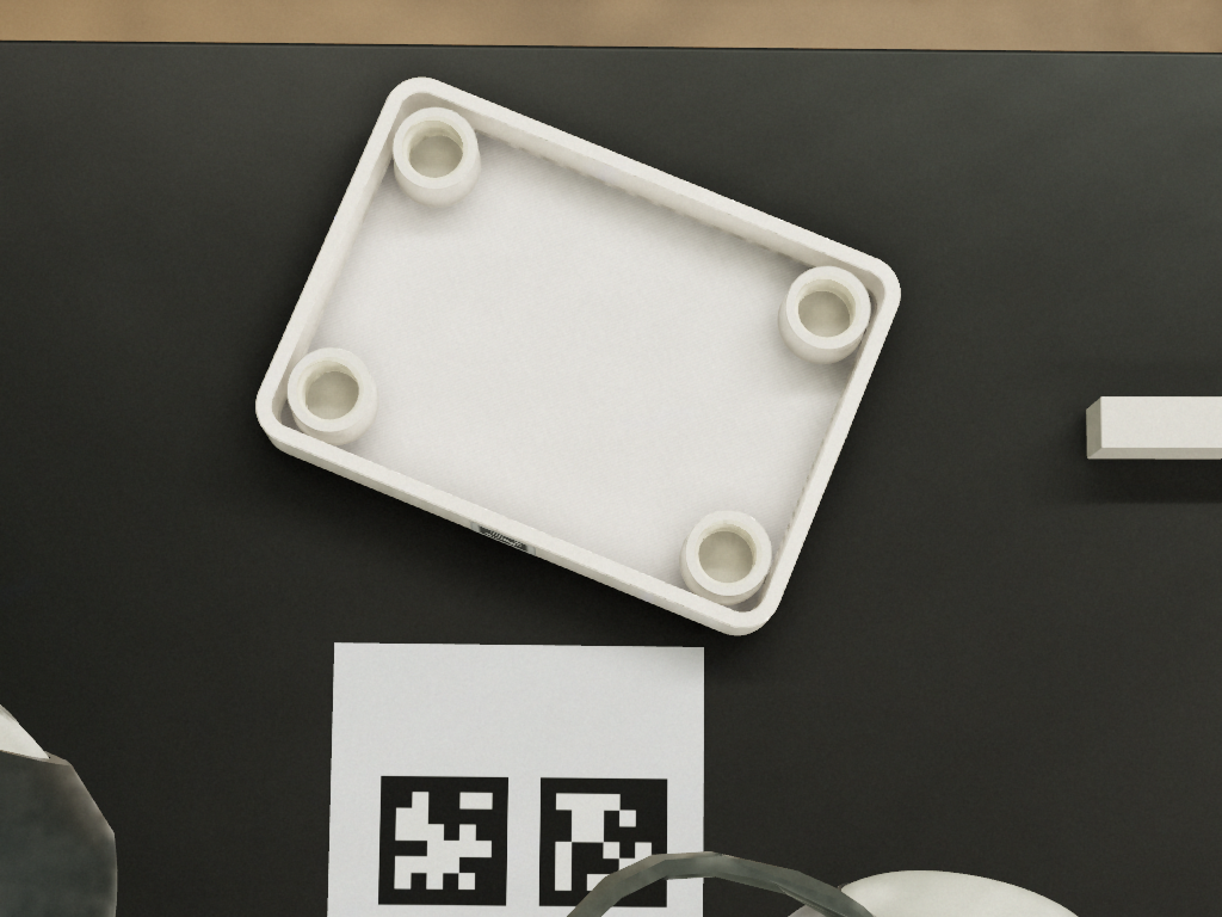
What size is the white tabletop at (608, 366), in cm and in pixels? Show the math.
Actual size ~ 21.1 cm
Edges: (321, 249), (837, 460)
Size in pixels = sqrt((837 - 321)**2 + (460 - 249)**2) = 557 px
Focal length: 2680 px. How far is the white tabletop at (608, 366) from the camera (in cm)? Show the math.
Distance from the camera = focal length * actual size / size in pixels = 2680 * 21.1 / 557 = 101.5 cm
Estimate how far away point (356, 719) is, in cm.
101.6
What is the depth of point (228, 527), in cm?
102.7
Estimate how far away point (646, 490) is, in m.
1.026
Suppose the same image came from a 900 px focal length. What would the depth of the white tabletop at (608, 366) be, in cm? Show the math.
Distance from the camera = focal length * actual size / size in pixels = 900 * 21.1 / 557 = 34.1 cm
